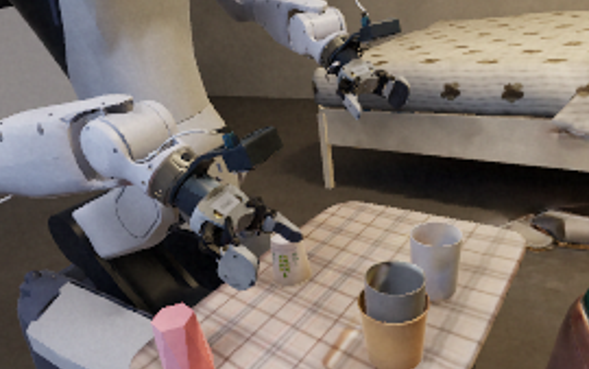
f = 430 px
Is the camera closer to the tan cup at column 400, row 350 than to pixel column 208, row 282? Answer yes or no. -> yes
For this image, is the camera closer to pixel column 352, row 239 or not, when compared with the paper cup at column 297, row 274? Answer yes or no. -> no
Which of the pink faceted cup at column 184, row 341 or pixel column 134, row 328 is the shorter distance from the camera? -> the pink faceted cup at column 184, row 341
What's the camera depth reading for pixel column 428, row 330, in inches? -> 23.1 inches
need distance the paper cup at column 297, row 274 to the pink faceted cup at column 184, row 341
(Unit: inches) -> 9.6 inches
